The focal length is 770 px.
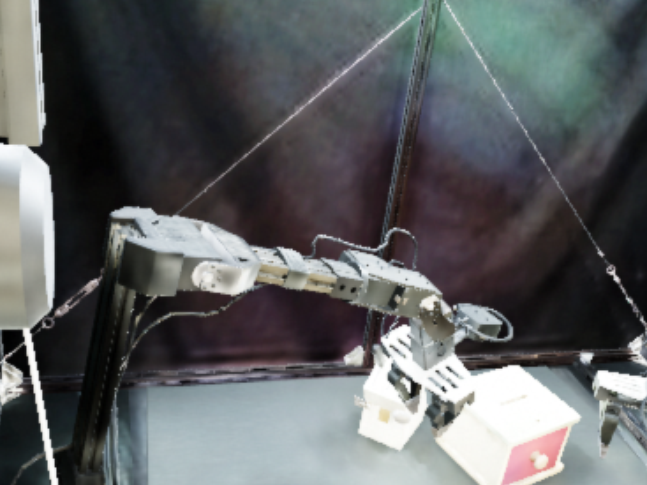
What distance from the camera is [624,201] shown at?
135.0 cm

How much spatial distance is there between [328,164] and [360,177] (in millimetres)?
56

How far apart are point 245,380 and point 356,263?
1.734 ft

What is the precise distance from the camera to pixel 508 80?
3.909ft

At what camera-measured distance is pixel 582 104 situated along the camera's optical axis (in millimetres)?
1242

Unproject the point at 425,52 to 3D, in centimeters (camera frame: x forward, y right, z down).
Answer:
(111.9, 14.8, -27.1)

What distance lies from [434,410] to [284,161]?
439mm

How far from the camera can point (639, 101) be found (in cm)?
126.4

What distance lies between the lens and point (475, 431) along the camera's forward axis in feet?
3.705

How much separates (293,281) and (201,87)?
0.420 metres

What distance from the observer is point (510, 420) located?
110.0 centimetres

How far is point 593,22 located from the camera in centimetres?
118.1

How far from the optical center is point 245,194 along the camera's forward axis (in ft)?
3.851

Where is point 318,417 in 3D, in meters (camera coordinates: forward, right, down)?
(1.234, -0.007, 0.284)

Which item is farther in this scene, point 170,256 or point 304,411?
point 304,411
